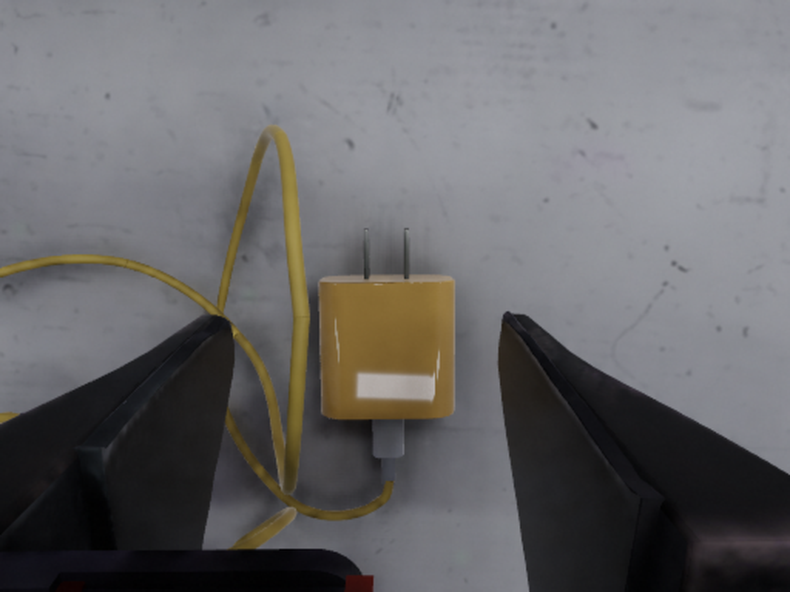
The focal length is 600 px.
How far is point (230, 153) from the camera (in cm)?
20.1
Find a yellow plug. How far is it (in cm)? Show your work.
Pixel: (372, 327)
Opposite edges: (320, 356), (455, 356)
Apparent size = 455 − 320 = 135 px
Real size ≈ 4.1 cm
Distance from the camera = focal length × real size ÷ apparent size = 600 × 4.1 ÷ 135 = 18.2 cm
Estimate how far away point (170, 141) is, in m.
0.201
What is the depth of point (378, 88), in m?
0.200
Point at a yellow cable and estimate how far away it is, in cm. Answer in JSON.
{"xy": [290, 470], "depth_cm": 12.5}
